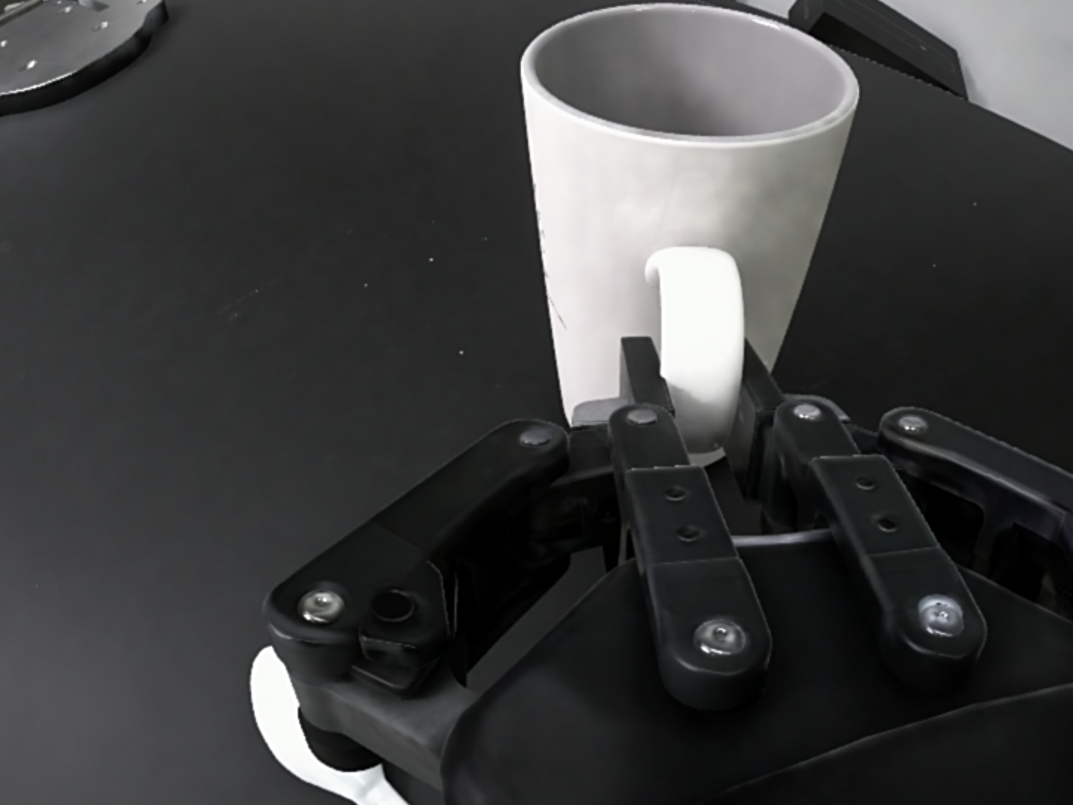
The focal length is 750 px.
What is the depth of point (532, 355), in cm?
28.2
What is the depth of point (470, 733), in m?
0.068
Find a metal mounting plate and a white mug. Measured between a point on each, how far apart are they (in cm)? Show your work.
Metal mounting plate: pixel (51, 57), depth ≈ 46.0 cm
White mug: pixel (714, 118), depth ≈ 22.4 cm
Offset in the image plane ≈ 46.6 cm
Depth offset = 46.0 - 22.4 = 23.6 cm
Straight-line distance = sqrt(offset in the image plane^2 + depth offset^2) = sqrt(46.6^2 + 23.6^2) = 52.2 cm
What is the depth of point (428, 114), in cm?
40.3
